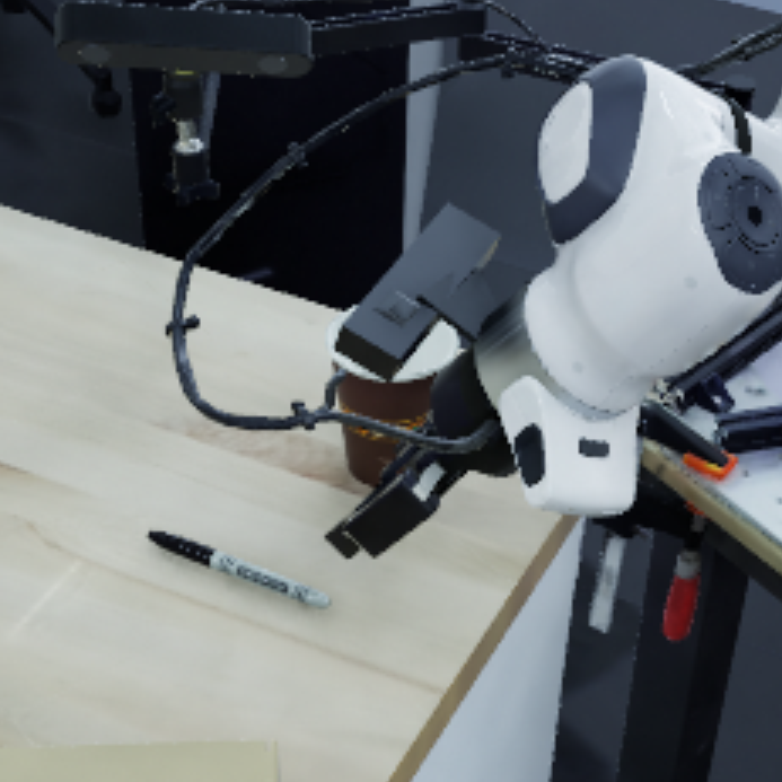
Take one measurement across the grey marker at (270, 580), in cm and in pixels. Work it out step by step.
Real size ~ 8.9 cm
Edges: (210, 557), (331, 605)
Size in the image = sqrt((331 - 210)**2 + (605 - 557)**2) = 130 px
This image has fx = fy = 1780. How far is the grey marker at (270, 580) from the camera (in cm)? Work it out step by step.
Depth = focal length * real size / size in the image = 1780 * 8.9 / 130 = 121.9 cm
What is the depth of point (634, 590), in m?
2.476
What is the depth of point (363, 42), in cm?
152.1
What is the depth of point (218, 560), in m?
1.164
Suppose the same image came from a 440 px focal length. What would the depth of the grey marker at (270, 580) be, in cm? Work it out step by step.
Depth = focal length * real size / size in the image = 440 * 8.9 / 130 = 30.1 cm
